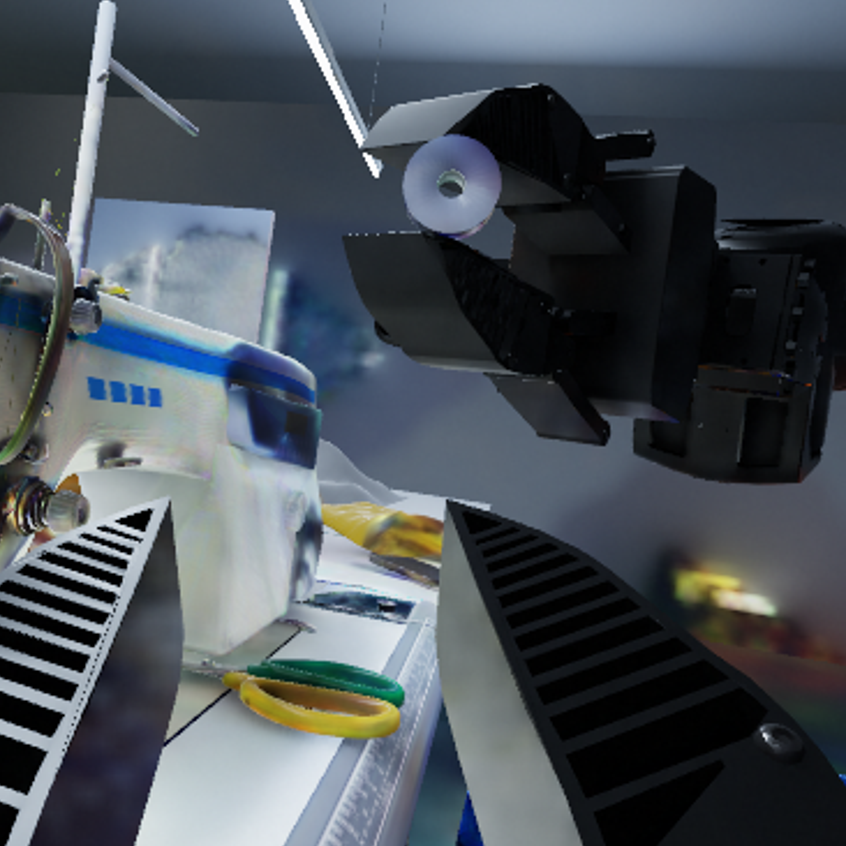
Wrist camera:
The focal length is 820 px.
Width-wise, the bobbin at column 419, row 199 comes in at 2.1cm.
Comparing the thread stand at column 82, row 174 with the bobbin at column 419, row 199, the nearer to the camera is the bobbin.
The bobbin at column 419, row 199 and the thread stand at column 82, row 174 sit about 84.0cm from each other.
